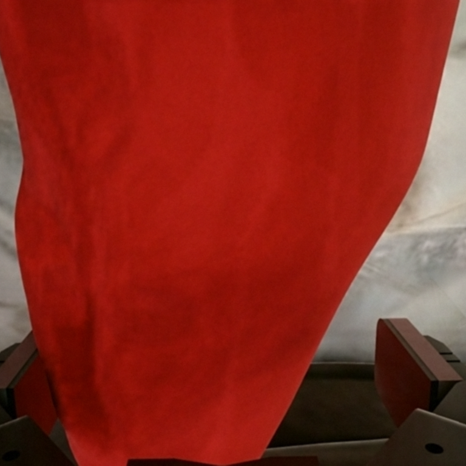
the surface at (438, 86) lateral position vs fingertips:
right: 6.2 centimeters
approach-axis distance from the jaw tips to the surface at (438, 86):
1.5 centimeters
